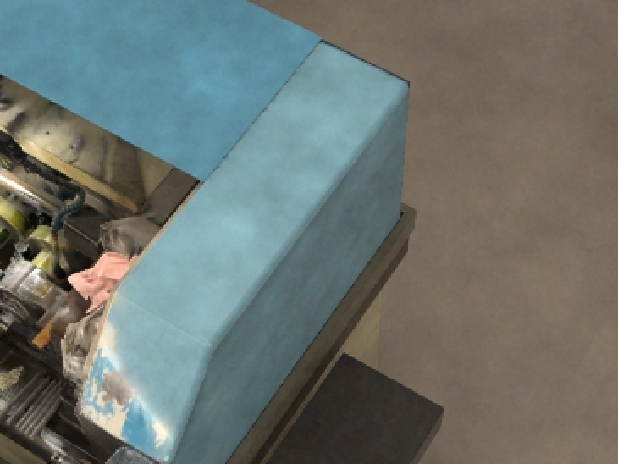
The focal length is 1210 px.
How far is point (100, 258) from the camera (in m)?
2.400
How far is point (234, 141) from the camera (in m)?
2.386
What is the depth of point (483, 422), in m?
3.646
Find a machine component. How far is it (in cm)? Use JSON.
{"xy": [21, 300], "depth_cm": 257.3}
